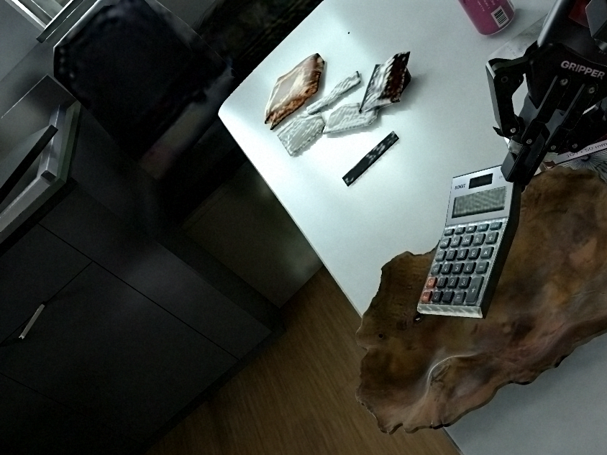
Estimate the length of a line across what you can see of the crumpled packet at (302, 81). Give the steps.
Real size ≈ 15.8 cm
Edges: (264, 112), (324, 65)
Size in pixels = √((324 − 264)² + (112 − 65)²) = 76 px
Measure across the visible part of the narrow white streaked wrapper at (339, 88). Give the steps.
Real size ≈ 12.3 cm
Edges: (307, 111), (358, 75)
Size in pixels = √((358 − 307)² + (111 − 75)²) = 62 px
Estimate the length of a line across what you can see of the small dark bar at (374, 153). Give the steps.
Real size ≈ 10.7 cm
Edges: (345, 182), (395, 134)
Size in pixels = √((395 − 345)² + (182 − 134)²) = 69 px
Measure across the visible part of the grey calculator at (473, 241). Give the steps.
Real size ≈ 14.5 cm
Edges: (453, 316), (495, 165)
Size in pixels = √((495 − 453)² + (316 − 165)²) = 157 px
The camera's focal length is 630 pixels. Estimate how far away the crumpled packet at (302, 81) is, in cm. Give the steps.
Depth = focal length × real size ÷ size in pixels = 630 × 15.8 ÷ 76 = 131.0 cm
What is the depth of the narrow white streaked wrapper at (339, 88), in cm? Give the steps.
Depth = focal length × real size ÷ size in pixels = 630 × 12.3 ÷ 62 = 125.0 cm
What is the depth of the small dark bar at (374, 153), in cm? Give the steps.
Depth = focal length × real size ÷ size in pixels = 630 × 10.7 ÷ 69 = 97.7 cm
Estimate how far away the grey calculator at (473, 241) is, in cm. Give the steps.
Depth = focal length × real size ÷ size in pixels = 630 × 14.5 ÷ 157 = 58.2 cm
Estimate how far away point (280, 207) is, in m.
2.039
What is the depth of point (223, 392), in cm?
210.2
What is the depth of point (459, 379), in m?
0.562
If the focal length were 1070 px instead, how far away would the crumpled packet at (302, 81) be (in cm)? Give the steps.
Depth = focal length × real size ÷ size in pixels = 1070 × 15.8 ÷ 76 = 222.4 cm
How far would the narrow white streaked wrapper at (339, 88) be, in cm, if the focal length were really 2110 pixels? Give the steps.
Depth = focal length × real size ÷ size in pixels = 2110 × 12.3 ÷ 62 = 418.6 cm
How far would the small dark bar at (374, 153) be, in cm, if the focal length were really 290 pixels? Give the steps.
Depth = focal length × real size ÷ size in pixels = 290 × 10.7 ÷ 69 = 45.0 cm
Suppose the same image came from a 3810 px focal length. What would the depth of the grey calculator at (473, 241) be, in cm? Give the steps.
Depth = focal length × real size ÷ size in pixels = 3810 × 14.5 ÷ 157 = 351.9 cm
